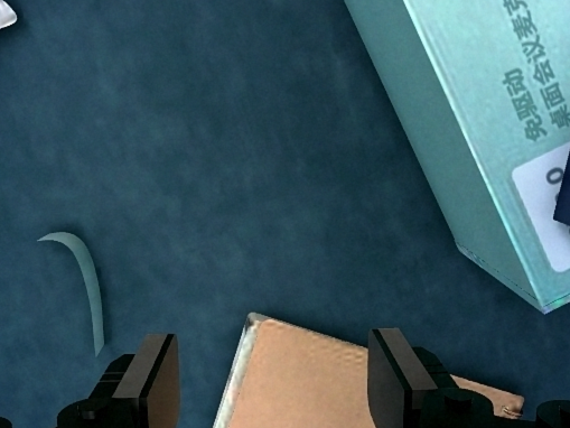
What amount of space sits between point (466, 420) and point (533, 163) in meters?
0.136

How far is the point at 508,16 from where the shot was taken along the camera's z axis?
208mm

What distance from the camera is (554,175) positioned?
21.7cm

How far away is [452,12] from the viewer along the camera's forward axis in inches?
8.15

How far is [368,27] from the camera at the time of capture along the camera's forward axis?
27.7 cm

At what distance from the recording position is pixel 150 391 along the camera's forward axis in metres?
0.119

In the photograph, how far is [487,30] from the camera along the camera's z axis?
208 millimetres

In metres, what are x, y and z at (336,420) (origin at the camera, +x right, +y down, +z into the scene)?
(0.028, 0.111, 0.330)

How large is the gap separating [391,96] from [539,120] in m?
0.100

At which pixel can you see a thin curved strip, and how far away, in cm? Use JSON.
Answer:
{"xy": [78, 244], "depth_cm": 31.3}

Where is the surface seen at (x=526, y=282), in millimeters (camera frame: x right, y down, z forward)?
(89, 25, 228)

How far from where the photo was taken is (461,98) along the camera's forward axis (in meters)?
0.212

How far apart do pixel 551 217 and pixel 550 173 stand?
1.6 cm

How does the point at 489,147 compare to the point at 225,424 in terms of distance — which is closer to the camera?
the point at 489,147

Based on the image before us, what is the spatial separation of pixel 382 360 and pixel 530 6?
0.448 feet

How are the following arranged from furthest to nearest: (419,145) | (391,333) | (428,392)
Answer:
(419,145) > (391,333) > (428,392)

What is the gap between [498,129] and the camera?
214 mm

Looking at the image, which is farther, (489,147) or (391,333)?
(489,147)
